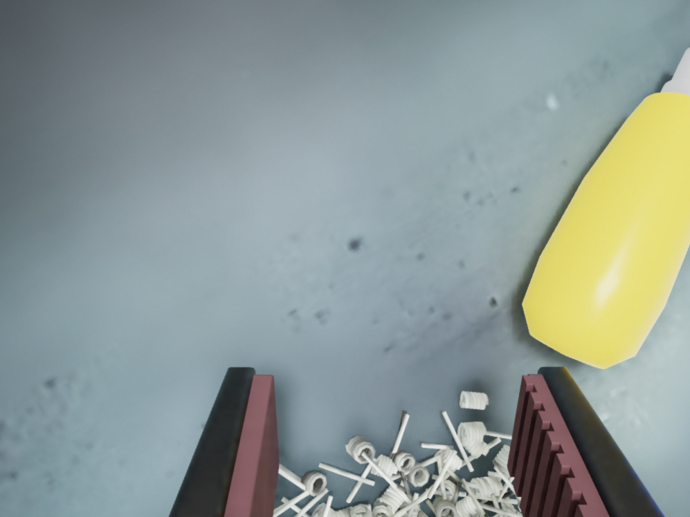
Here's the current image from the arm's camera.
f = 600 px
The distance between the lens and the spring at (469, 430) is 13.2 cm.
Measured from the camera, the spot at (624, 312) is 11.3 cm away.
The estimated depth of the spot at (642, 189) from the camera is 11.6 cm.
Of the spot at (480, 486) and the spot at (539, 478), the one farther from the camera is the spot at (480, 486).
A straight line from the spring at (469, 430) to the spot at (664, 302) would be 4.8 cm long.
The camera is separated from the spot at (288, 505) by 12.8 cm.
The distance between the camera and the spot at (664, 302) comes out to 11.8 cm.
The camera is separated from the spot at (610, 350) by 11.5 cm.
